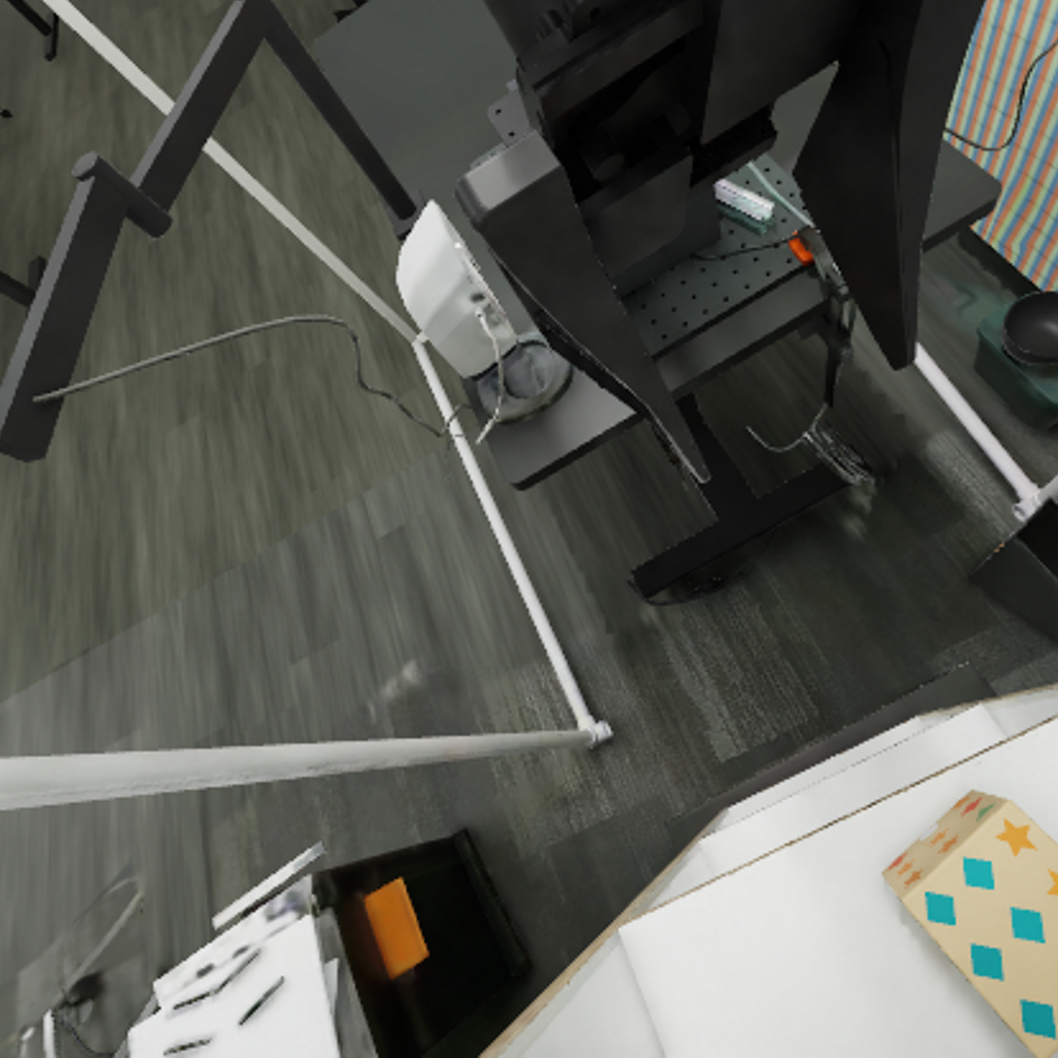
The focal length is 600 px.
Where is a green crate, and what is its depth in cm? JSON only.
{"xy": [1028, 392], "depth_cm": 128.5}
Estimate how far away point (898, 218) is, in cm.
16.2
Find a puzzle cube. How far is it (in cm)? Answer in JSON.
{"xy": [1054, 931], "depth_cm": 20.9}
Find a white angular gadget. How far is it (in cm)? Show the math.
Position in the image: (484, 346)
Opposite edges: (400, 255), (537, 416)
Apparent span = sqrt((537 - 400)^2 + (416 - 255)^2) = 211 px
Real span: about 21.2 cm
Distance = focal length * real span / apparent span = 600 * 21.2 / 211 = 60.3 cm
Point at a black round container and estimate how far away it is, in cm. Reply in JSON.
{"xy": [1031, 318], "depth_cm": 128.0}
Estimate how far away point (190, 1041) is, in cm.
79.4
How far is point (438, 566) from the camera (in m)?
1.702
